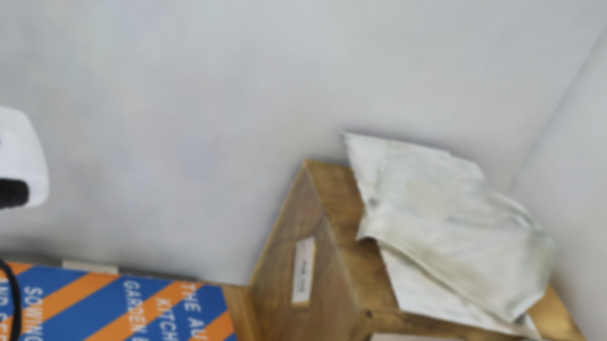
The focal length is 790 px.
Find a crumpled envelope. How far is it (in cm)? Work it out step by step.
Pixel: (507, 283)
Edges: (379, 182), (550, 274)
Size in the image = sqrt((550 - 379)^2 + (274 - 182)^2) = 194 px
Physical size ≈ 16.0 cm
Depth = focal length * physical size / size in the image = 790 * 16.0 / 194 = 65.2 cm
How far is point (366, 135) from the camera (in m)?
0.747
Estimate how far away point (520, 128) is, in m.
0.770
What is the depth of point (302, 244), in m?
0.709
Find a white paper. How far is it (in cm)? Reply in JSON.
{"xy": [429, 296], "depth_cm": 60.3}
